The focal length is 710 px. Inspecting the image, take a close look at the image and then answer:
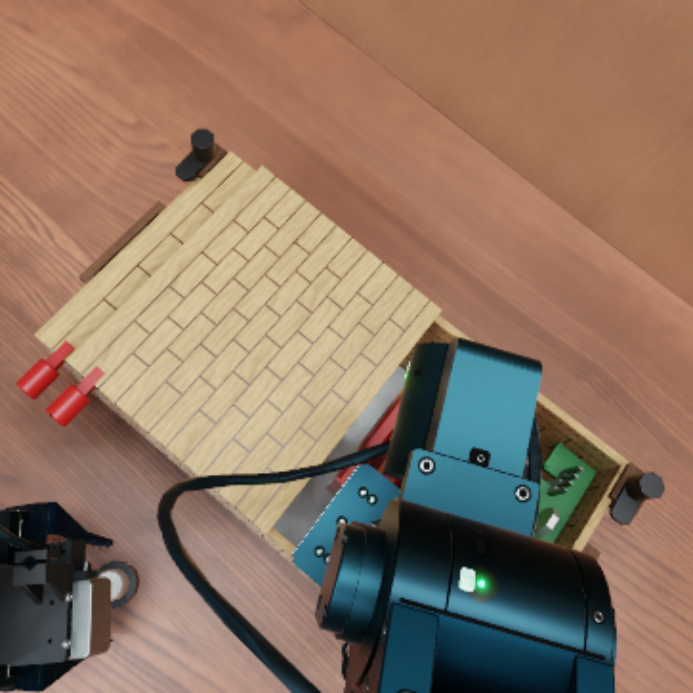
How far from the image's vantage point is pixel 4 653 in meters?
0.417

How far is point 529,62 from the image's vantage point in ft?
1.956

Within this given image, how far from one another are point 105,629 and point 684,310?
22.28 inches

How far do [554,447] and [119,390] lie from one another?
308 millimetres

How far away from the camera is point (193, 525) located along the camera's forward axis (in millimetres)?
577

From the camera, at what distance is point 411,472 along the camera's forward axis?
27.3 centimetres

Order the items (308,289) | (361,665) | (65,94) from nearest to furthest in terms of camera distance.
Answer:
(361,665) → (308,289) → (65,94)

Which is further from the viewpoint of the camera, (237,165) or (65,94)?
(65,94)

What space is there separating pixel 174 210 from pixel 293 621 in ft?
1.065

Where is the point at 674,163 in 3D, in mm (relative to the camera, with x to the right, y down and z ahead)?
(269, -151, 576)

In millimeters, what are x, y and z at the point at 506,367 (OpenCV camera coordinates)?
(64, 8, 286)

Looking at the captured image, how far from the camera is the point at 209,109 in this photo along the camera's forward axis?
2.239 feet

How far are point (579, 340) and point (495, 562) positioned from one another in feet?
1.582

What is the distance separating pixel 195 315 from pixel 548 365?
34.1 cm

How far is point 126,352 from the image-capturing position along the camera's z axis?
45.3cm

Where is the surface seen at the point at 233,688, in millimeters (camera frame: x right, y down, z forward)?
(-84, 251, 550)

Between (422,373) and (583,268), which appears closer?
(422,373)

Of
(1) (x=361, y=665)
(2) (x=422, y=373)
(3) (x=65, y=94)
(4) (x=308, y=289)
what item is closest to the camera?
(1) (x=361, y=665)

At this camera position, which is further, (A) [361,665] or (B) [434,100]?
(B) [434,100]

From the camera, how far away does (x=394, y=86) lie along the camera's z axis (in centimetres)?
71.6

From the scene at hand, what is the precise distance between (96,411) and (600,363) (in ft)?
1.462

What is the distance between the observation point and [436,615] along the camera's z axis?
0.672ft

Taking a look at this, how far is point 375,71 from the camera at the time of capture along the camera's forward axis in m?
0.719
